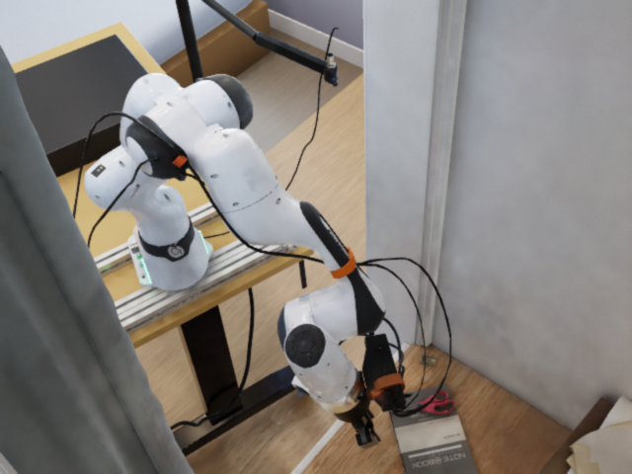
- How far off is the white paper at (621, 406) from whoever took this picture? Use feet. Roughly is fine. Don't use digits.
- Four feet.
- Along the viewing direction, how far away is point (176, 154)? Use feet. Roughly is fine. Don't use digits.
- Four feet.
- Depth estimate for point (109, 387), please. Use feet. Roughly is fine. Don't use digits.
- Four feet.
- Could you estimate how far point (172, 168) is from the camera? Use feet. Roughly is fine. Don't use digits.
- Four feet.
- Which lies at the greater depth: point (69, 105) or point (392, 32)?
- Point (69, 105).
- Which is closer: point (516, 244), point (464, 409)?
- Point (516, 244).
